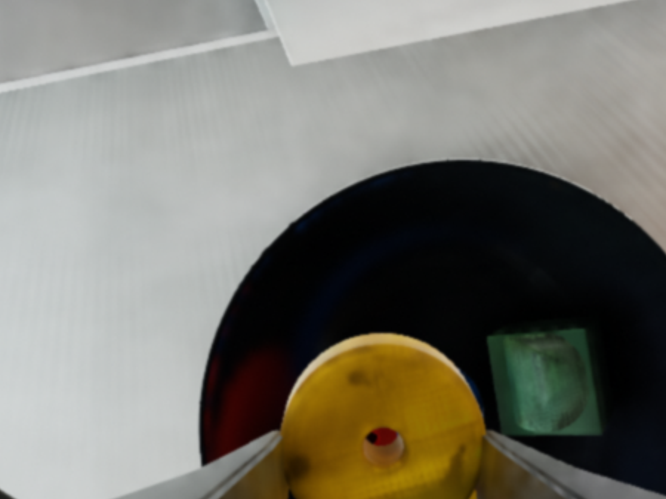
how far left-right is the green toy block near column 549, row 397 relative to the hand From here, 6.4 cm to the right.
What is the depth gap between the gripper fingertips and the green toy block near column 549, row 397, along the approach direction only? The green toy block near column 549, row 397 is 9.3 cm ahead.
